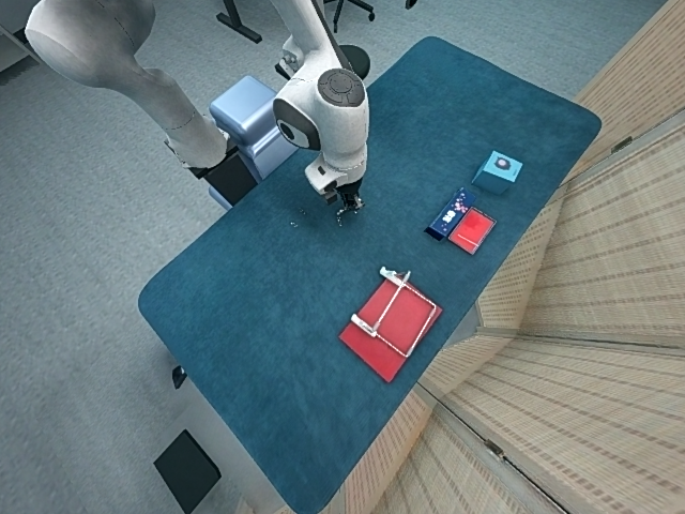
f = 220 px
> is the red box at (470, 240) further away than 1000 mm from cam
True or false?
false
> Depth order question: does pixel (510, 289) come after the light blue box at (501, 171) going away from the camera? True or false?
true
> Is pixel (614, 492) in front of the dark blue box at (453, 207), as seen from the camera? True or false?
true
> From the camera's point of view, which is nearer: pixel (116, 66) or pixel (451, 436)?
pixel (116, 66)
> the depth at pixel (593, 353)? (Unit: mm) Leave out the unit.
597
> Pixel (209, 327) is how far from the camera? (Unit: mm) Leave out the unit.
590
> What depth would a depth sensor at the camera report for pixel (219, 366)? (Unit: mm) Leave out the unit.
560
